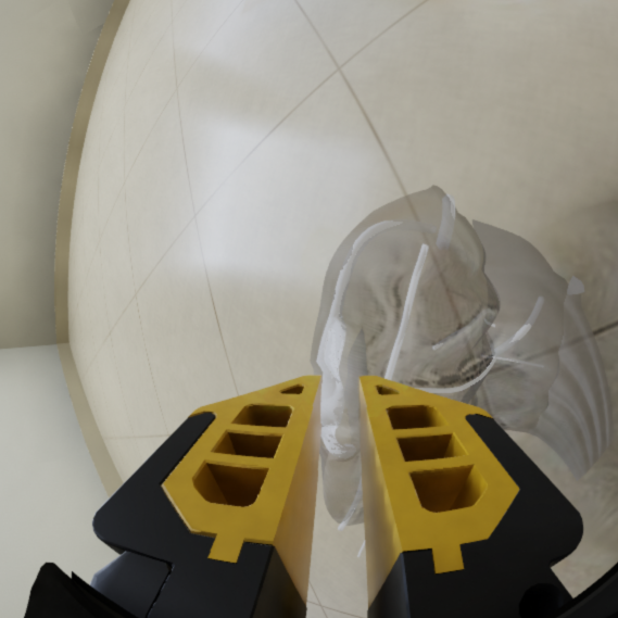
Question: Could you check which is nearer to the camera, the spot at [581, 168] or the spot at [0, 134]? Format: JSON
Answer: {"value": "spot at [581, 168]"}

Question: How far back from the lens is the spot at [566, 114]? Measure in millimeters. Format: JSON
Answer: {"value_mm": 145}

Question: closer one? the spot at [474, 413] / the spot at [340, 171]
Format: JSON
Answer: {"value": "spot at [474, 413]"}

